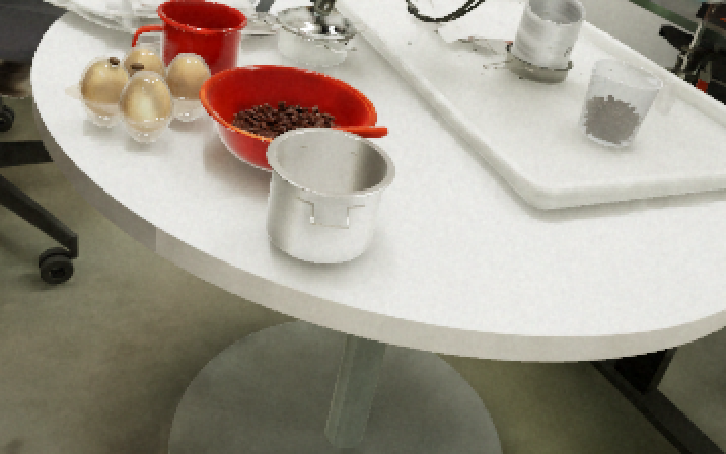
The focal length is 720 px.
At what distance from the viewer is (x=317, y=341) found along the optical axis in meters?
1.501

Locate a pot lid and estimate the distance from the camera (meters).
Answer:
(307, 23), 0.863 meters

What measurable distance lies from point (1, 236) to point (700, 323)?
4.838 feet

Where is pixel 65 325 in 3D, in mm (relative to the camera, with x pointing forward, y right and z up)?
(1446, -564, -184)

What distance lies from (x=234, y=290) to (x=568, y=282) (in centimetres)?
27.6

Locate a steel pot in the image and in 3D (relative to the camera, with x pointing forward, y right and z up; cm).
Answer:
(341, 203), at (53.6, -1.5, 1.8)

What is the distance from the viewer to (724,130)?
0.947m

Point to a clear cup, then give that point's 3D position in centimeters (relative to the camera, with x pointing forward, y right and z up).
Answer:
[625,112], at (80.0, 30.3, 13.2)

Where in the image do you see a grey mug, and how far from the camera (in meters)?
(554, 15), 0.970 meters

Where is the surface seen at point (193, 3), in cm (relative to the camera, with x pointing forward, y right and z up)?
(77.6, -18.3, 24.4)

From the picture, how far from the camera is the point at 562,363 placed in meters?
1.588

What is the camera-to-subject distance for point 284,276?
1.811 ft

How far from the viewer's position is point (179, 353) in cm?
143.5

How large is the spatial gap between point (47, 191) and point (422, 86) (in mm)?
1251

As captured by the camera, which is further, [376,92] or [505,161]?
[376,92]

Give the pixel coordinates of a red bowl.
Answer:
[315, 92]

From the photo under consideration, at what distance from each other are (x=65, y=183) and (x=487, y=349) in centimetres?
152.0

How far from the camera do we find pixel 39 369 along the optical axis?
135.2 centimetres

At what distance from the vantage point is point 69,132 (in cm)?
66.3

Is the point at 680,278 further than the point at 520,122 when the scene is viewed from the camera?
No

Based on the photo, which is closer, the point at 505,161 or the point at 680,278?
the point at 680,278

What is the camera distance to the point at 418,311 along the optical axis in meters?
0.546
